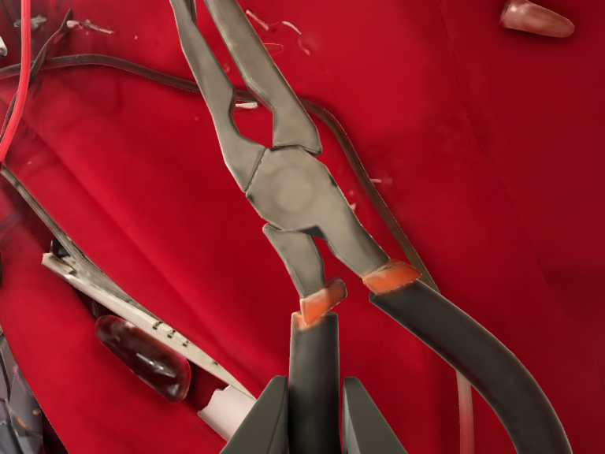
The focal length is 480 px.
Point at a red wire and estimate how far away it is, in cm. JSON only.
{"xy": [4, 143], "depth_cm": 20.2}
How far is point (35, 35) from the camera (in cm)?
24.1
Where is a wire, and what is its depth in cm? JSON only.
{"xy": [313, 109], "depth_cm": 21.4}
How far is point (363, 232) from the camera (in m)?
0.100
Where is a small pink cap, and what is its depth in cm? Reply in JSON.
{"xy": [517, 18], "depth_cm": 19.5}
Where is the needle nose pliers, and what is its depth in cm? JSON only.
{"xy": [494, 370], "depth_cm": 10.3}
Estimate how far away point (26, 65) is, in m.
0.198
